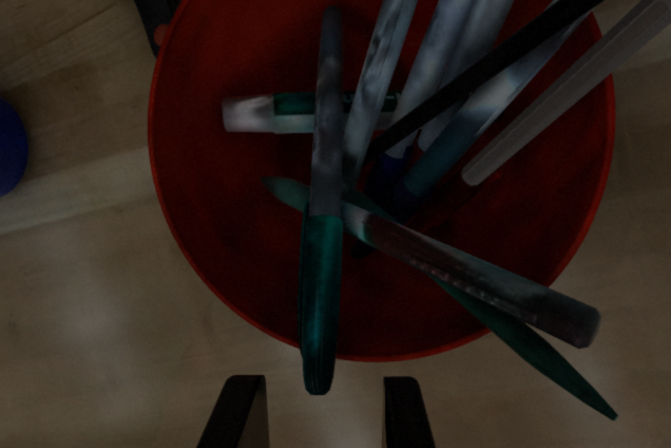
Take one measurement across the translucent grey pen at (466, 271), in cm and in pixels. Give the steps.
True span ≈ 1.0 cm
Endpoints: (459, 289), (473, 256)
Span in the image = √((473 − 459)² + (289 − 256)²) = 36 px
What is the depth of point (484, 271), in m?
0.118
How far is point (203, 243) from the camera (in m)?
0.152
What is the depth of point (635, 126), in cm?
18.6
